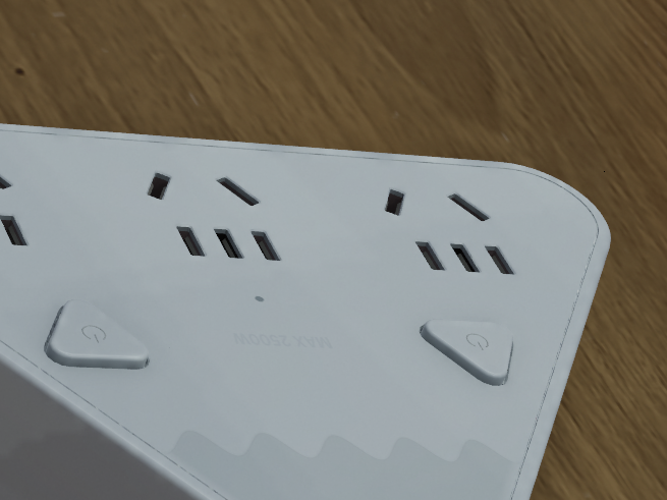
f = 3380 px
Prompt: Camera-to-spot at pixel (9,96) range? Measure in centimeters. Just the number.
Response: 57.1

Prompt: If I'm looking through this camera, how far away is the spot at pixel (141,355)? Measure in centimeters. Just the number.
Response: 47.9

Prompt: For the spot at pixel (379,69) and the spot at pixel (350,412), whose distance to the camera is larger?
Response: spot at pixel (379,69)

